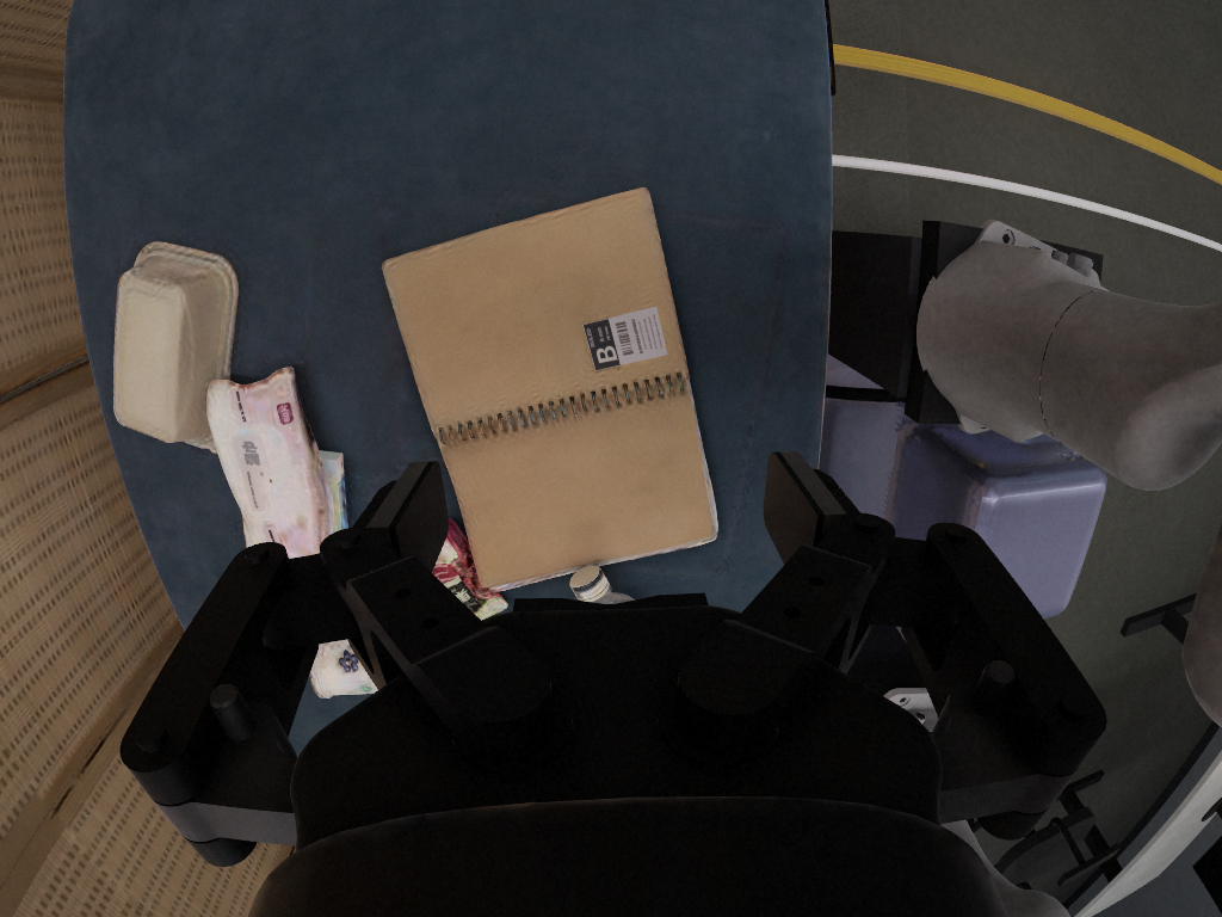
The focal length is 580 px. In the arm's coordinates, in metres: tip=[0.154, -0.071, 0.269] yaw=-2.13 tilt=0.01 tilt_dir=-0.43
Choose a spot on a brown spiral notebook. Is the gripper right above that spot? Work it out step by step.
Brown spiral notebook: pixel (536, 307)
Going straight down, the gripper lands at: (600, 315)
Error right in the image ≈ -0.047 m
Error up in the image ≈ 0.008 m
Image right, in the arm's axes = (cos(yaw), sin(yaw)) = (cos(-2.13), sin(-2.13)) = (-0.531, -0.848)
Image up, in the arm's axes = (-sin(yaw), cos(yaw)) = (0.848, -0.531)
Move = error right × image right + error up × image up = -0.047 × (-0.531, -0.848) + 0.008 × (0.848, -0.531) = (0.032, 0.036) m
Target = tip + move = (0.154, -0.071) + (0.032, 0.036) = (0.186, -0.035) m
Distance to move = √(0.032² + 0.036²) = 0.048 m
Lined up (within 0.02 m)? 0.048 ≥ 0.02, so no
